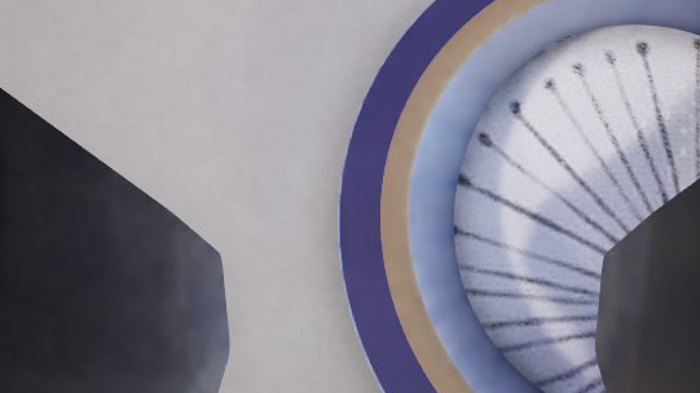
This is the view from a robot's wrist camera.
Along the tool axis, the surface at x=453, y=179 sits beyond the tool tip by 0.06 m.
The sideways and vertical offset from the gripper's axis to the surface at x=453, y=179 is 0.01 m right and 0.02 m down.
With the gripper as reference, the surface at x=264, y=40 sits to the left.
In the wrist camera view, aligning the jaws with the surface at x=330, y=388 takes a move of 0.01 m left and 0.05 m down.
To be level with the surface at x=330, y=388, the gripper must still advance 0.05 m.
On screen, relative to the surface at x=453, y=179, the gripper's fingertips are lower.
